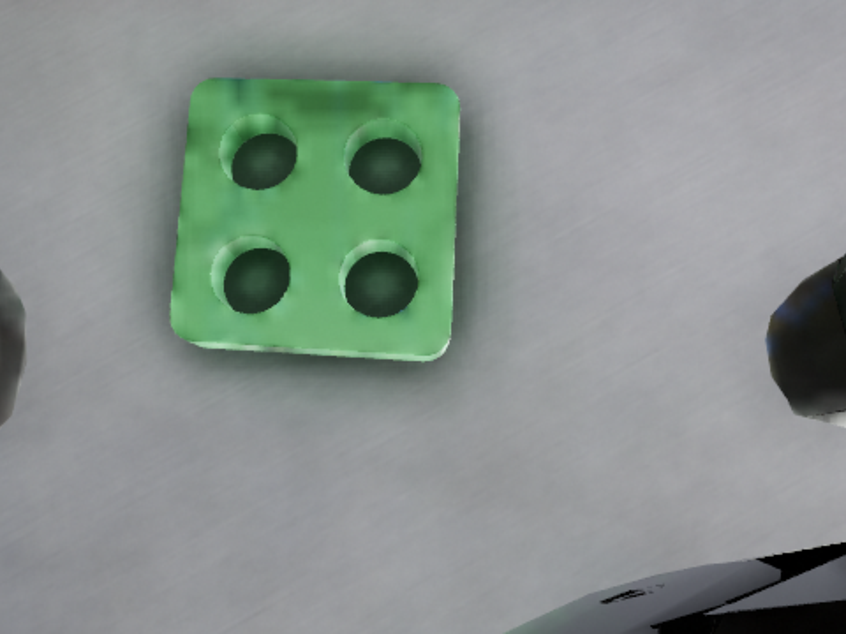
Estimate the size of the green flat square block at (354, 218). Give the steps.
Actual size ≈ 4.3 cm
Opposite edges: (179, 211), (454, 223)
Size in pixels = √((454 - 179)² + (223 - 211)²) = 275 px
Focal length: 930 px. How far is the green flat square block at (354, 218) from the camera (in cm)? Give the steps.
Distance = focal length × actual size / size in pixels = 930 × 4.3 / 275 = 14.5 cm
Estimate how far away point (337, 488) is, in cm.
14.9
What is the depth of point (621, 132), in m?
0.156
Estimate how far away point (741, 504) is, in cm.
14.8
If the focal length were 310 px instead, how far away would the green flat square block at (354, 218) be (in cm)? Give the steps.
Distance = focal length × actual size / size in pixels = 310 × 4.3 / 275 = 4.8 cm
